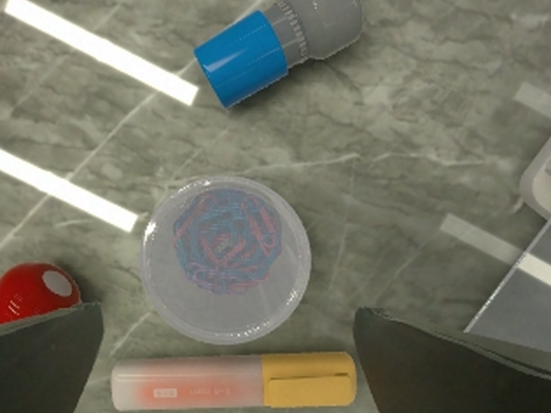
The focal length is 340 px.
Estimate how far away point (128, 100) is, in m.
0.162
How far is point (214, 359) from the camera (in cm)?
16.8
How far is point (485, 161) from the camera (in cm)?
16.6
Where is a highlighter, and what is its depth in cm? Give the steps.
Position in the image: (170, 378)
Edge pixels: (112, 385), (261, 380)
Apparent size = √((261 - 112)² + (385 - 380)²) = 149 px
Real size ≈ 7.1 cm
Distance = focal length · real size / apparent size = 340 · 7.1 / 149 = 16.2 cm
